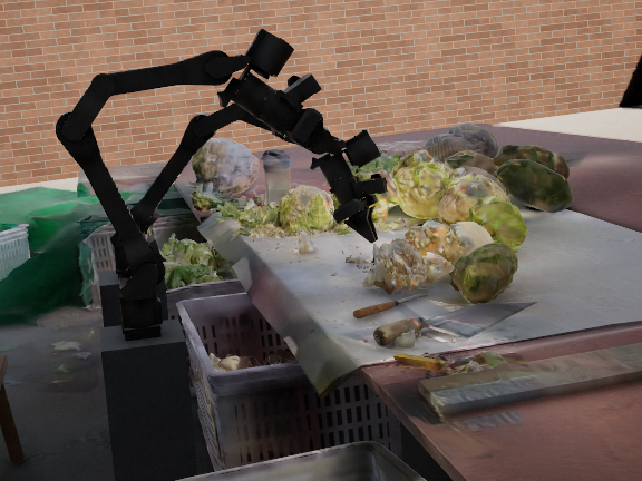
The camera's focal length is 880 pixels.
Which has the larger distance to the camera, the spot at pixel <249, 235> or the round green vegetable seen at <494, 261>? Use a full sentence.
Ranking the spot at pixel <249, 235> and the round green vegetable seen at <494, 261> by depth, the farther comes out as the spot at pixel <249, 235>.

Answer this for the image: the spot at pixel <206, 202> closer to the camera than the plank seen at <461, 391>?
No.

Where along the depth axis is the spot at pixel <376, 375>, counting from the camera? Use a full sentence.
The camera is separated from the spot at pixel <376, 375> by 1.26 m.

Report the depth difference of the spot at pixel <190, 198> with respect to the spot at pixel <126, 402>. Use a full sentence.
Compared with the spot at pixel <126, 402>, the spot at pixel <190, 198> is farther from the lens by 1.66 m.

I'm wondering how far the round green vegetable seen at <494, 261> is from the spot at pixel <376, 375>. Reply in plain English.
Straight-line distance, the spot at pixel <376, 375> to the round green vegetable seen at <494, 261>: 0.42 m.

